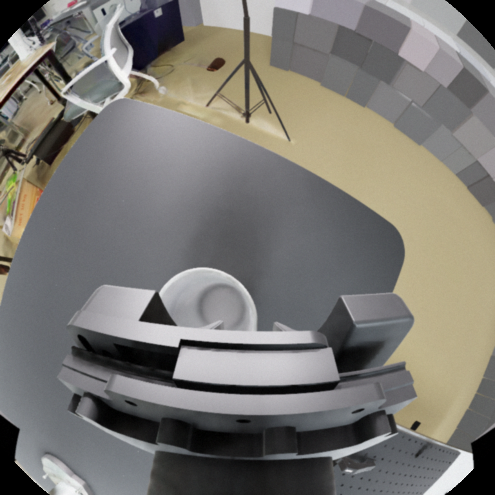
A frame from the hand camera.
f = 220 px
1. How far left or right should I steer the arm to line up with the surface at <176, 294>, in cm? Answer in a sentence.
Centering the tool tip on the surface at <176, 294> calls for a sideways translation of 6.8 centimetres left.
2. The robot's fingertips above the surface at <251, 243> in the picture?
No.
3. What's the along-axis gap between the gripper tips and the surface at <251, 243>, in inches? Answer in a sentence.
The approach-axis offset between the TCP and the surface at <251, 243> is 6.1 inches.
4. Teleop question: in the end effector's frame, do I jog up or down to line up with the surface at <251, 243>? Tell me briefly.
It's down in the gripper's frame.
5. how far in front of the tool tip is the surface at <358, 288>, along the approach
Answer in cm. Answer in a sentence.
Projected onto the approach axis, the distance from the fingertips to the surface at <358, 288> comes to 11.6 centimetres.
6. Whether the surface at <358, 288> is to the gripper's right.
yes
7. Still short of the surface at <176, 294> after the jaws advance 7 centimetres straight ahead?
no
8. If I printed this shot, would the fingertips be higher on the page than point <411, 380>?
Yes.
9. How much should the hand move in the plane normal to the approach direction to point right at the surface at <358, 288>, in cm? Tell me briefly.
Move 15.6 centimetres right and 6.5 centimetres down.
